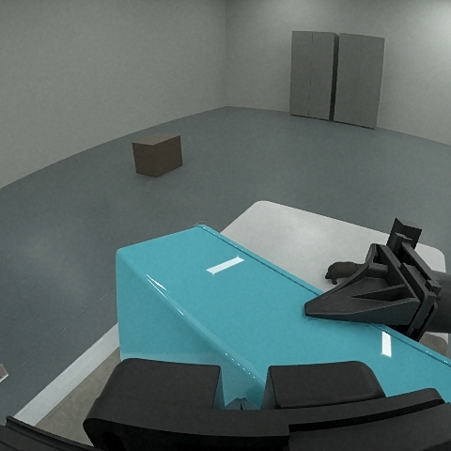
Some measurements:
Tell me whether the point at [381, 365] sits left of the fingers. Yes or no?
No

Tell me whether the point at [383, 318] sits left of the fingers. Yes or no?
No

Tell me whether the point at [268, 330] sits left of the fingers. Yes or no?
No

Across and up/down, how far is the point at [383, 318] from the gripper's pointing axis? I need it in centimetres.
Right: 9.7 centimetres and up: 2.6 centimetres

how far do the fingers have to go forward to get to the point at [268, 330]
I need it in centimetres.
About 3.5 centimetres

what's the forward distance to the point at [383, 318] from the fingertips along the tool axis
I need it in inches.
About 1.6 inches

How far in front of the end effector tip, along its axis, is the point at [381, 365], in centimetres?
About 0.9 centimetres

